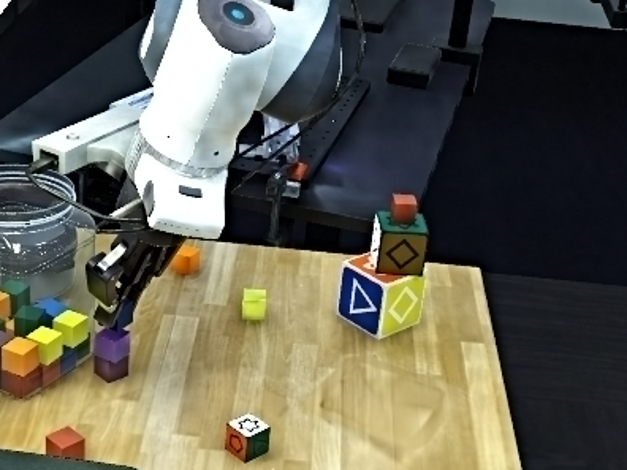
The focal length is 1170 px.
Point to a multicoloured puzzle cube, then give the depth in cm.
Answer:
(406, 257), 129.6 cm

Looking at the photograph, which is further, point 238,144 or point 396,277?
point 238,144

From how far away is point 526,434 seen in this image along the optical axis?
8.112 feet

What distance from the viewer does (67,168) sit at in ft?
3.393

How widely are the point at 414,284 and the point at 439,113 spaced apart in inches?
24.48

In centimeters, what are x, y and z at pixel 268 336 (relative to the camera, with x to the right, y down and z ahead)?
(-5.0, 11.2, 129.7)

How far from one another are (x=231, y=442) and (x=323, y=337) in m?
0.244

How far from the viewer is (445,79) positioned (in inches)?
79.94

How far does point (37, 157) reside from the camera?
1.042 metres

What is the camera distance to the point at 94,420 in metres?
1.125

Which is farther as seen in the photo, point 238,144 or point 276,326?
point 238,144

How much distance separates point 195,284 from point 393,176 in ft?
1.234

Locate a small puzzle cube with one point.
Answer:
(254, 443)

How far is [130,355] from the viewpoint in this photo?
1.235m

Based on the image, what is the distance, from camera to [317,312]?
1.355 metres

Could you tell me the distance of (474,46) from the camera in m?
2.141

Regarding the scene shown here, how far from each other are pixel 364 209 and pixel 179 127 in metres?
0.563

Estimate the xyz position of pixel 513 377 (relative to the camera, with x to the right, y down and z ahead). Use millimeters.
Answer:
(459, 326, 2674)

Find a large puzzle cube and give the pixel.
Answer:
(363, 301)

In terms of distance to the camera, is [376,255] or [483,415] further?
[376,255]
